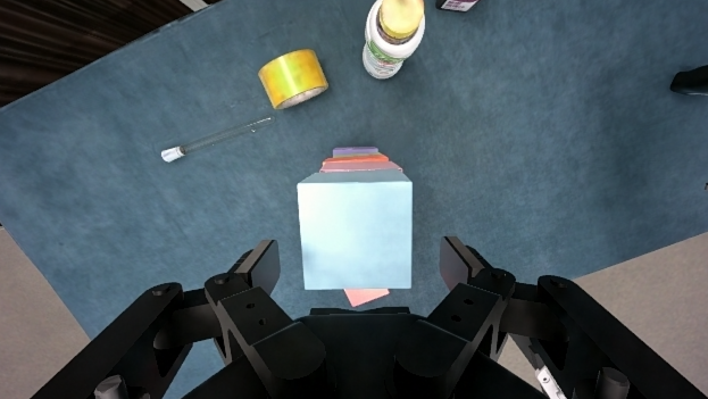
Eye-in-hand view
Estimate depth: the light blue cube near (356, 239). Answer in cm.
17.1

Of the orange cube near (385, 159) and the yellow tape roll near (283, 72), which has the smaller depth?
orange cube

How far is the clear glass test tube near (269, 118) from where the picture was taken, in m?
0.468

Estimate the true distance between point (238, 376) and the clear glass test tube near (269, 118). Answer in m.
0.454

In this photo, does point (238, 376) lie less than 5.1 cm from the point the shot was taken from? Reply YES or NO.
NO

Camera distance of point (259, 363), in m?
0.060

